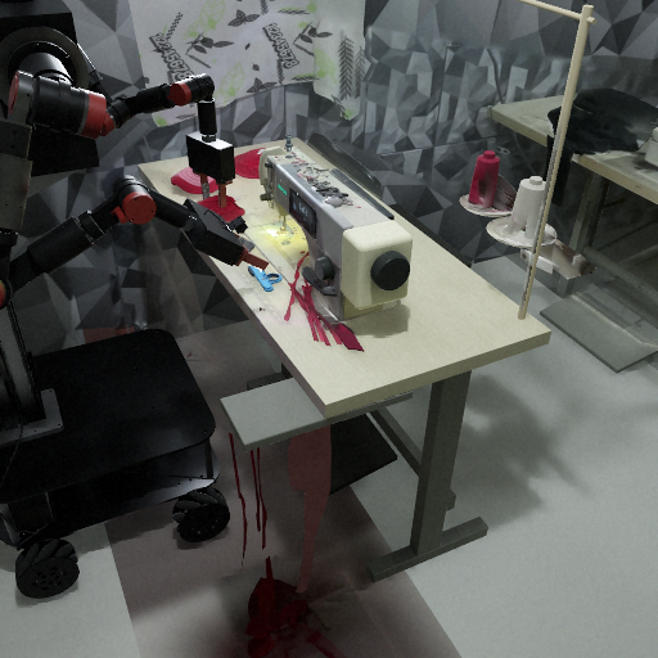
is the handwheel at pixel (384, 271) nearer to camera compared to the red thread cone at pixel (481, 181)
Answer: Yes.
Please tell me whether the spot at (261, 48) or the spot at (252, 351) is farther from the camera.
Answer: spot at (252, 351)
Camera-wise, the spot at (386, 391) or the spot at (460, 542), which is closer?
Answer: spot at (386, 391)
For this image, determine the depth of the spot at (116, 195). (in meters) Number only.
Answer: 1.19
What depth would a depth sensor at the camera report for the spot at (45, 104) (meters)? Number only.
Answer: 1.09
Camera-to-spot at (176, 405) range (meters)? Number only.
Answer: 1.94
